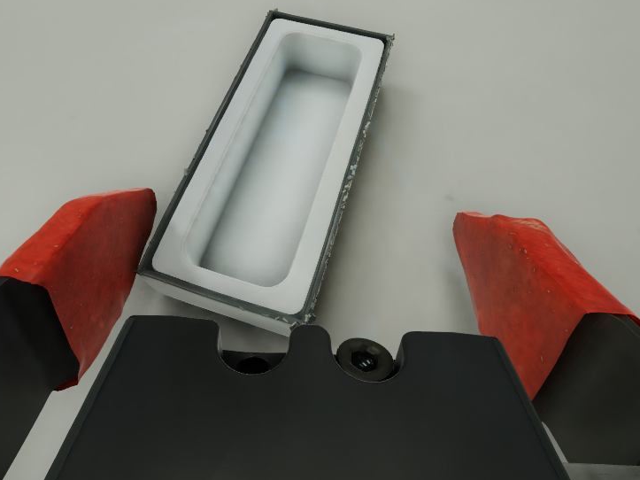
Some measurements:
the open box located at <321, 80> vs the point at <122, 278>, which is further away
open box located at <321, 80>
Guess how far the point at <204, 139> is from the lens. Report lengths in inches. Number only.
4.5
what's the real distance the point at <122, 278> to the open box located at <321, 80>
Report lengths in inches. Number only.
4.1
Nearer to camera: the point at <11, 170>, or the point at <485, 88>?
point at <11, 170>
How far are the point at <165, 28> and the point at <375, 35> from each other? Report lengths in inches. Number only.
3.6
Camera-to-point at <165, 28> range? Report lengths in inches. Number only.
6.3
